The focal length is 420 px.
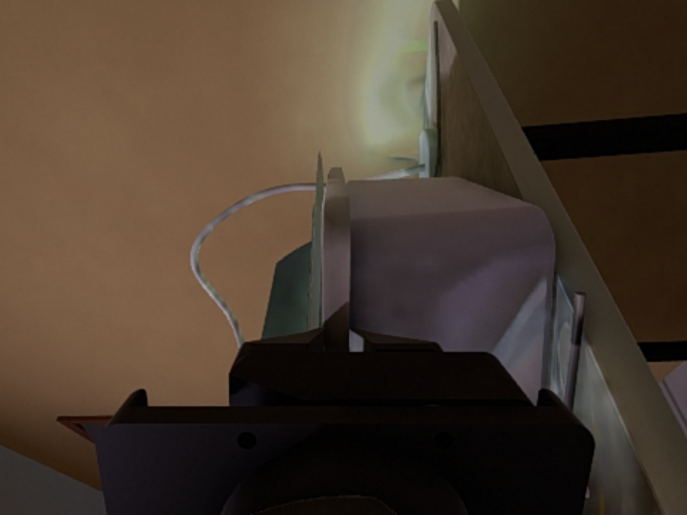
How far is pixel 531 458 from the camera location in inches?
3.43

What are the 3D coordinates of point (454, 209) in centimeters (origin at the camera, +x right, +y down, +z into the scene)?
(5.6, -2.4, 21.5)

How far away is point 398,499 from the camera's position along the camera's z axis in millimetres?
73

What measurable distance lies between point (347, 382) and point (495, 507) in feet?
0.133

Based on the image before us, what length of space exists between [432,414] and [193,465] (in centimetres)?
5.1

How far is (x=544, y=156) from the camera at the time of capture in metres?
0.486

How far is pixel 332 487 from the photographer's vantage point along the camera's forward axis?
0.241 ft

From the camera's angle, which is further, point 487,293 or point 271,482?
point 487,293

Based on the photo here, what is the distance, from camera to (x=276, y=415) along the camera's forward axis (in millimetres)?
86

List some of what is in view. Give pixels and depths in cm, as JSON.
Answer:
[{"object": "thin dark rod", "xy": [571, 364], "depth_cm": 18.7}]

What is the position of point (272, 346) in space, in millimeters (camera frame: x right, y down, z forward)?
(-19, 24, 112)

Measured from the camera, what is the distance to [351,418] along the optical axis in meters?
0.085

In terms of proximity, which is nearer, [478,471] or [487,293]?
[478,471]

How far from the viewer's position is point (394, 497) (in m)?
0.073

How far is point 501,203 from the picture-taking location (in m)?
0.226

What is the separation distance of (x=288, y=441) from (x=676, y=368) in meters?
1.592

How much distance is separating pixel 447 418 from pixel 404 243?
0.371ft

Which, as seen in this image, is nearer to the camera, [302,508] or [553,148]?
[302,508]
